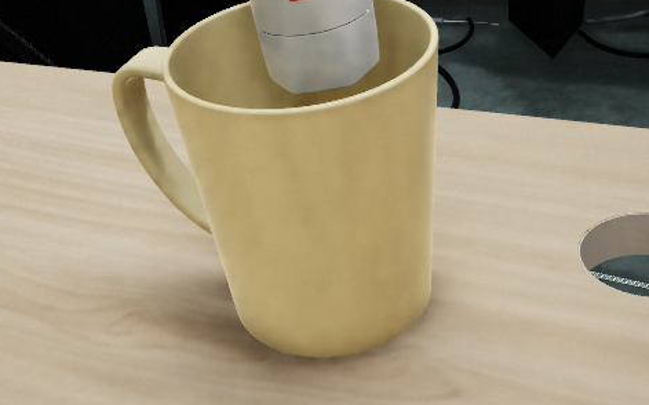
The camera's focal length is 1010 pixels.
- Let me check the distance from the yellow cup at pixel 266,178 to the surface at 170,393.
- 8.8 centimeters or so.
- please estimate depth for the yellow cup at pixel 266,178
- Approximately 29.8 centimeters.
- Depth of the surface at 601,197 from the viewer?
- 40.4 centimeters.
